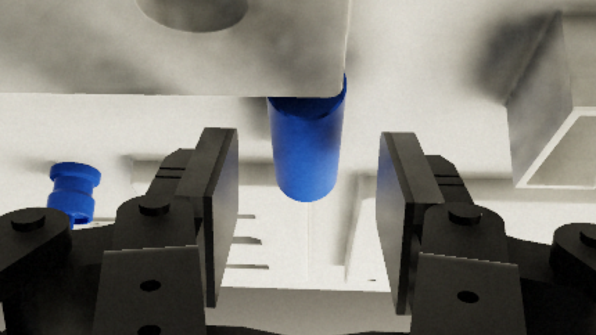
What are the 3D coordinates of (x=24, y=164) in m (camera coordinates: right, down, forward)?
(-0.081, -0.001, 0.212)

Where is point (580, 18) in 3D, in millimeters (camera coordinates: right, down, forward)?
(50, -27, 132)

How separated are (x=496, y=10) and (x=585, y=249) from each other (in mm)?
49

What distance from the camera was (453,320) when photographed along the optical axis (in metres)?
0.080

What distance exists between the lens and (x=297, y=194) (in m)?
0.181

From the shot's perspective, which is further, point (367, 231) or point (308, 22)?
point (367, 231)

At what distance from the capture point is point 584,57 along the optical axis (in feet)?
0.423

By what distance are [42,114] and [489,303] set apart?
0.132 metres

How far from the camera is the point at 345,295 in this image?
15.91 inches

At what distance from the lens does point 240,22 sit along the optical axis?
0.114 m

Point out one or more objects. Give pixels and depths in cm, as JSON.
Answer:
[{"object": "blue stepped cylinder", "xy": [81, 177], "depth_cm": 20.9}]

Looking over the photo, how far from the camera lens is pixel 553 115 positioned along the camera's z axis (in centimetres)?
13.5

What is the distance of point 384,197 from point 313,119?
2.2 cm

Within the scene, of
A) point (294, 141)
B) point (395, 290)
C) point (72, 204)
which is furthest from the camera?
point (72, 204)

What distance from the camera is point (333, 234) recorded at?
0.270 metres

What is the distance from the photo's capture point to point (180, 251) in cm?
9.2

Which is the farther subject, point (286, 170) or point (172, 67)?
point (286, 170)

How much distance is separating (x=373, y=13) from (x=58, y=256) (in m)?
0.071
